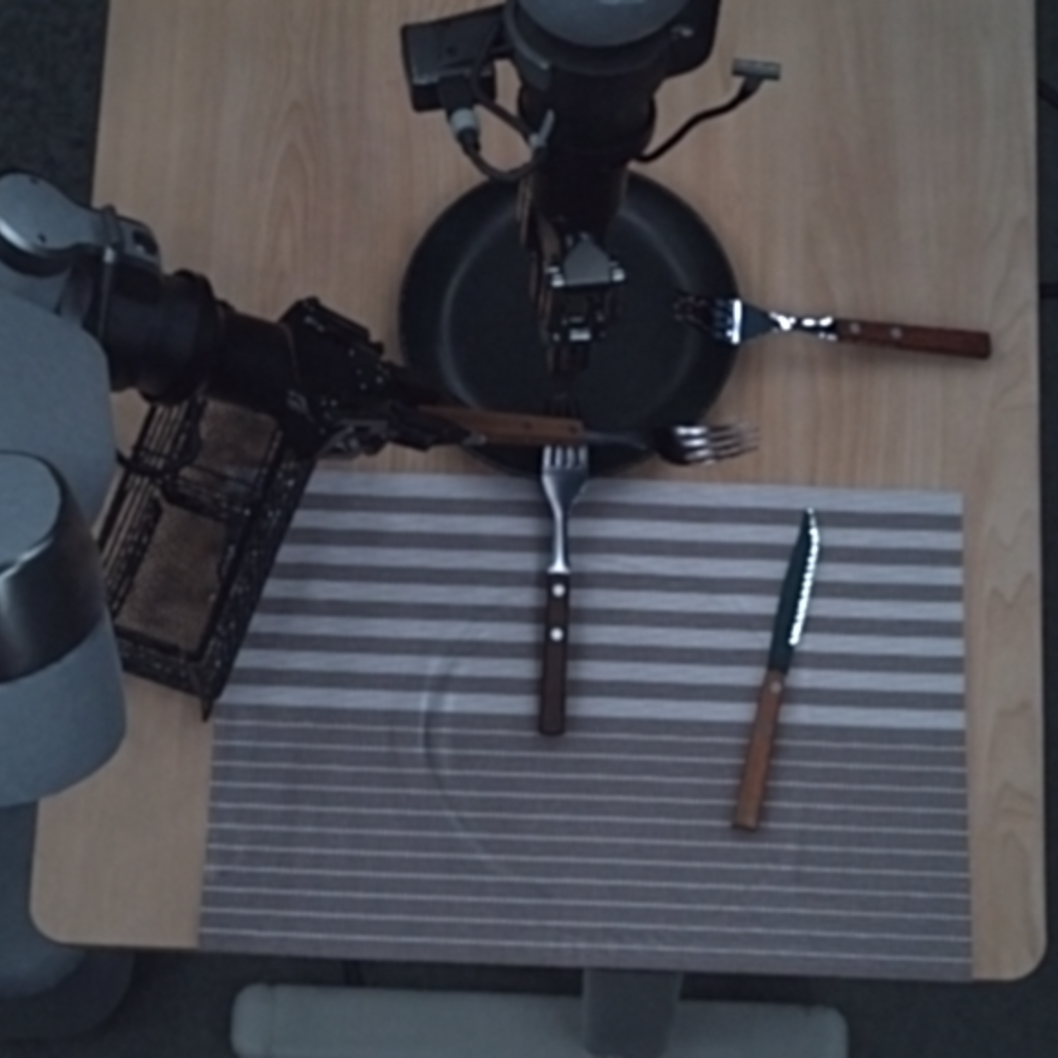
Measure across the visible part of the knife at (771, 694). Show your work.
Physical size ≈ 20.3 cm
Endpoints: (743, 829), (810, 512)
Apparent size = √((810 − 743)² + (829 − 512)²) = 324 px
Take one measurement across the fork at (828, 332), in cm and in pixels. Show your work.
Physical size ≈ 19.7 cm
Endpoints: (679, 312), (989, 354)
Apparent size = √((989 − 679)² + (354 − 312)²) = 313 px
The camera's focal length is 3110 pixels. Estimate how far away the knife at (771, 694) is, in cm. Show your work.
Distance from the camera = focal length × physical size ÷ apparent size = 3110 × 20.3 ÷ 324 = 194.9 cm
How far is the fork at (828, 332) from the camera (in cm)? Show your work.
Distance from the camera = focal length × physical size ÷ apparent size = 3110 × 19.7 ÷ 313 = 195.7 cm
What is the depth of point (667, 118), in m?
1.989
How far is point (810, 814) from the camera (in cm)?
184.5
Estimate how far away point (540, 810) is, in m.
1.851
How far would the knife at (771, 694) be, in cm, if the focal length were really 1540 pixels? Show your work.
Distance from the camera = focal length × physical size ÷ apparent size = 1540 × 20.3 ÷ 324 = 96.5 cm
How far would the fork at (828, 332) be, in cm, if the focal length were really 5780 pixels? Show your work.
Distance from the camera = focal length × physical size ÷ apparent size = 5780 × 19.7 ÷ 313 = 363.8 cm
